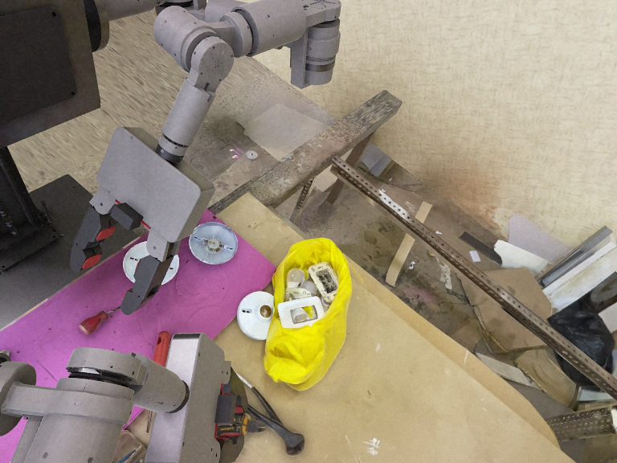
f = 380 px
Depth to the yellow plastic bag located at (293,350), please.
approximately 0.755 m

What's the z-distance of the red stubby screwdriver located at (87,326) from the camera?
approximately 0.745 m

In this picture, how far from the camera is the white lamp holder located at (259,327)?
approximately 0.868 m

